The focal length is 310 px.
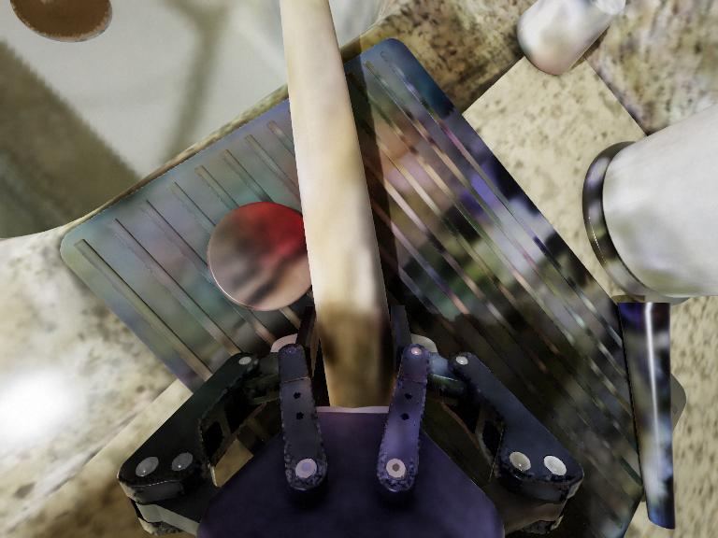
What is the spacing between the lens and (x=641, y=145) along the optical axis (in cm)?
27.9

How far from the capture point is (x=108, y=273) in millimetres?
172

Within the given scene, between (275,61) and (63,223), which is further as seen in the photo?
(275,61)

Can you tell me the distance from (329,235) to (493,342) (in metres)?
0.16

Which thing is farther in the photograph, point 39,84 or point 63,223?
point 39,84

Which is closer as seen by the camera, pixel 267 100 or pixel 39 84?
pixel 267 100

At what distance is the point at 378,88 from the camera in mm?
242

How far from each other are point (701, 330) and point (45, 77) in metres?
0.82

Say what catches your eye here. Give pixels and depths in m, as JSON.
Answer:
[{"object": "round lid", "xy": [254, 239], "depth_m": 0.189}, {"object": "rolling pin", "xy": [342, 176], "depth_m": 0.162}, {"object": "dark utensil", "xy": [656, 455], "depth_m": 0.242}]

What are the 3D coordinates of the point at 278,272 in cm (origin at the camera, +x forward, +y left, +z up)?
(19.0, 4.9, -0.2)

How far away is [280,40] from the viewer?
1.534 feet

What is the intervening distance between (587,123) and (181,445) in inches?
16.70

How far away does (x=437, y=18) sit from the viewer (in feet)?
0.94

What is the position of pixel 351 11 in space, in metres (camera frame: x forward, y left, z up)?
(0.360, 0.009, 0.299)

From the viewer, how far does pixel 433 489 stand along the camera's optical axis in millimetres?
89

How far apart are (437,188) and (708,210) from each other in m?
0.19

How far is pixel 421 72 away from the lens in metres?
0.26

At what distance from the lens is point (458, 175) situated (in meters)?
0.25
